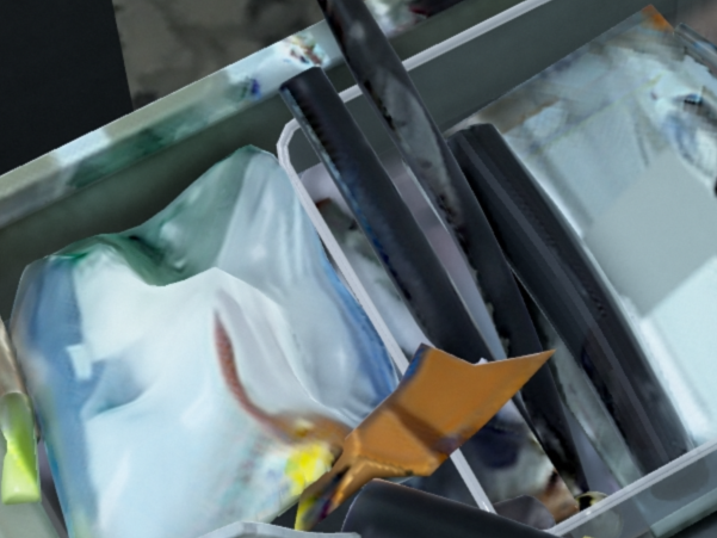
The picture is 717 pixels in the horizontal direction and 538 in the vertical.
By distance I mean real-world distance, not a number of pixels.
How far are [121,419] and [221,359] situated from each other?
3.3 cm

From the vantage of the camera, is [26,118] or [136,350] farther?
[26,118]

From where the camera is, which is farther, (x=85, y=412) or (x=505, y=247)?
(x=505, y=247)

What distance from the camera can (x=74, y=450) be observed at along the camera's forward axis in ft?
3.497

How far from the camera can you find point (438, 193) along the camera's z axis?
1.131 meters

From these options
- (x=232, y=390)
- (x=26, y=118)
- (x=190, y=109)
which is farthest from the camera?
(x=26, y=118)

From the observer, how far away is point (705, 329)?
1.151 metres

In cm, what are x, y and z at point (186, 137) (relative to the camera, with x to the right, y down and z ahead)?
(-5.2, -4.0, 113.4)

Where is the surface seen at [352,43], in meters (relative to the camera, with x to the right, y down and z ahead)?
(-0.002, -0.068, 1.126)

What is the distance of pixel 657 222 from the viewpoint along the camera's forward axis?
1.166m

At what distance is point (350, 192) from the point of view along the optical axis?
3.696 ft

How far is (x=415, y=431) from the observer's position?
1076 millimetres

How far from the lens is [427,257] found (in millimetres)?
1127

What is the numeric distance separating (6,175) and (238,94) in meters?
0.074

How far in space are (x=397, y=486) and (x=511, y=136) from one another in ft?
0.549

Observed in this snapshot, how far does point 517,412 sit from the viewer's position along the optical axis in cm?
112.0

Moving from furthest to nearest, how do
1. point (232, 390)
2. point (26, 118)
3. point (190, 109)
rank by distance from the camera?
point (26, 118)
point (190, 109)
point (232, 390)

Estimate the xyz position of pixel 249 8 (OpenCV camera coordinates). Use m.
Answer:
(-0.055, -0.132, 1.904)

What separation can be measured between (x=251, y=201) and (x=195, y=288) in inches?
2.09

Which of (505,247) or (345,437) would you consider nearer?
(345,437)

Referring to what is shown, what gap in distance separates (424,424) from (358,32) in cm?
12.6

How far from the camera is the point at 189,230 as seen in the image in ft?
3.739

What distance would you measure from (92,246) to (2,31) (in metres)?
0.203
